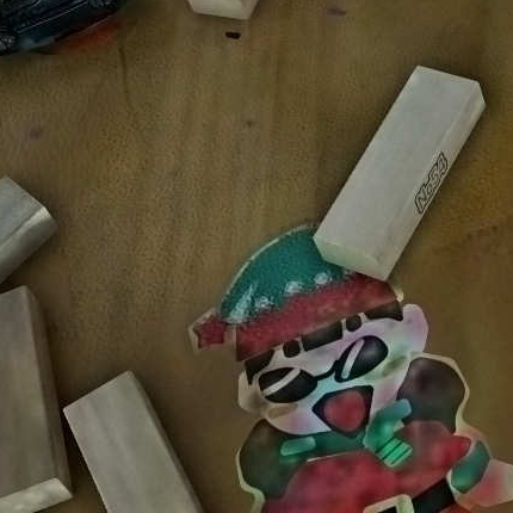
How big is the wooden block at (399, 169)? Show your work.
Real size: about 7.7 cm
Opposite edges: (344, 267), (454, 75)
Size in pixels = sqrt((454 - 344)^2 + (267 - 75)^2) = 221 px
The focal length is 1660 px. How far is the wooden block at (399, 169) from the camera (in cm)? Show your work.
Distance = focal length * real size / size in pixels = 1660 * 7.7 / 221 = 57.8 cm
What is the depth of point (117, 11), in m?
0.642
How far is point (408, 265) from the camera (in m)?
0.542
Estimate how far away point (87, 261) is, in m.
0.577
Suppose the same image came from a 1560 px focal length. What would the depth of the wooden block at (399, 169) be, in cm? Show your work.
Distance = focal length * real size / size in pixels = 1560 * 7.7 / 221 = 54.4 cm
